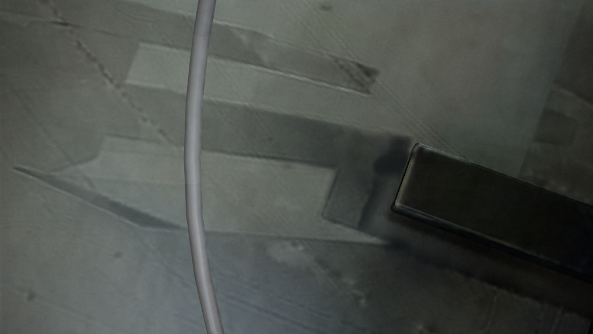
Q: How far would I have to move to get from point (33,80) to point (430,246) in a straight line, in centimeters? Roughly is fine. Write numbers in words.
A: forty centimetres
Q: How far would I have to move to get from point (91,301) to point (526,45) in a straight line, in centimeters? Roughly is fine. Write numbers in words.
A: forty-eight centimetres
Q: How far would I have to move to get from point (428,236) to point (92,7) in a straight line, in centimeters? Roughly is fine. Write numbers in words.
A: thirty-eight centimetres
Q: Quick one: depth of point (430,246), in centimeters? Roughly is fine. Write numbers in words.
A: one hundred six centimetres
